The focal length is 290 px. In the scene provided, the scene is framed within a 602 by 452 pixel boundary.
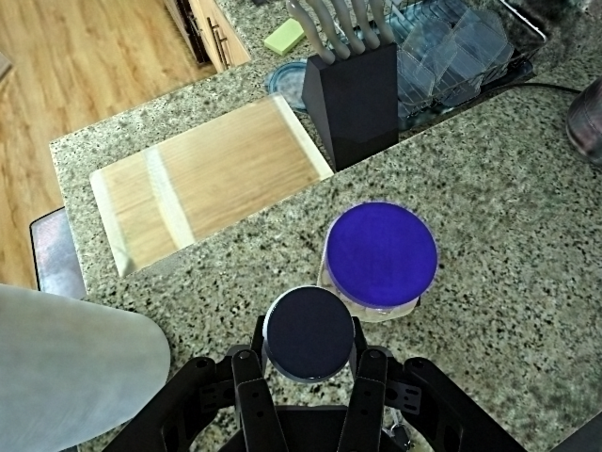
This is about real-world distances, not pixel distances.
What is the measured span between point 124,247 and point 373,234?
20.31 inches

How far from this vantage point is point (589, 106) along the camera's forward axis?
50.1 centimetres

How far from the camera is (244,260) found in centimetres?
48.0

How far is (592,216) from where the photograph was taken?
0.50m

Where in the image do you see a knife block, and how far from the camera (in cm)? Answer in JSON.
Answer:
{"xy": [369, 115], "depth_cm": 61.3}

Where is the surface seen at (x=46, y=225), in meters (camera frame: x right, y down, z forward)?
(-0.736, -0.001, 0.850)

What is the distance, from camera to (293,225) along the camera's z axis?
0.50 metres

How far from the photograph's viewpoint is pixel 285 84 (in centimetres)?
76.1

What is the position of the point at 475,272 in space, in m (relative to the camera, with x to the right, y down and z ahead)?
(0.278, 0.074, 0.468)

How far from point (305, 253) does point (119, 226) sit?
1.324 feet

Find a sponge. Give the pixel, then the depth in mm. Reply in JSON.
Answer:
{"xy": [291, 34], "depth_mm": 810}

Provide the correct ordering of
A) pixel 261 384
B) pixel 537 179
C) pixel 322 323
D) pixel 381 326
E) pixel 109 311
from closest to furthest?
pixel 261 384 < pixel 322 323 < pixel 109 311 < pixel 381 326 < pixel 537 179

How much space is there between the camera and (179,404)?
0.374 feet

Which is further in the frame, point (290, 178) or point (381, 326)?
point (290, 178)

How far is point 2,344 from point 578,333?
653mm

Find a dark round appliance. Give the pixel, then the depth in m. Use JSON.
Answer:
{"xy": [586, 112], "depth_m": 0.509}

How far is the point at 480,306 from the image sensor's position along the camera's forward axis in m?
0.45

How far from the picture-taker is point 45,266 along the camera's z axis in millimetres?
803

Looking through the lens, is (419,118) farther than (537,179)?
Yes

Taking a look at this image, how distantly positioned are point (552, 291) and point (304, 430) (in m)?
0.53
